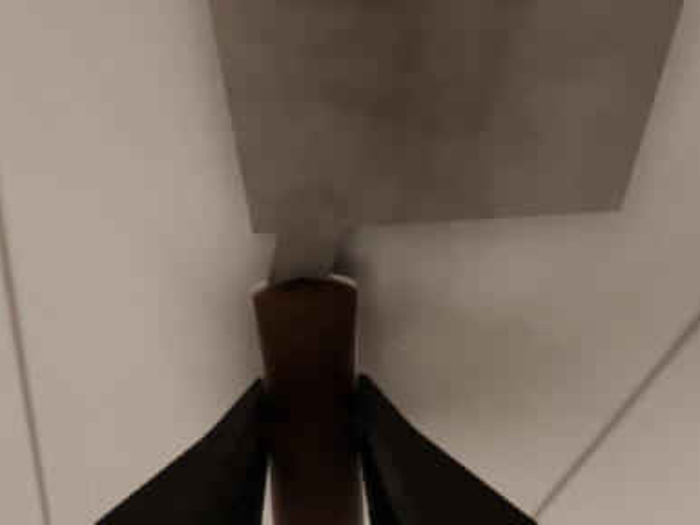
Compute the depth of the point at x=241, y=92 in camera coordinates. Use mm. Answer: 70
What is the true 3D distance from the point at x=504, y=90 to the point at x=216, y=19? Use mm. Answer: 55
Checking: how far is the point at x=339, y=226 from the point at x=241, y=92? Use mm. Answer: 34
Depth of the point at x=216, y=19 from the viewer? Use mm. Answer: 65
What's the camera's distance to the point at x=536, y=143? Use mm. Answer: 79
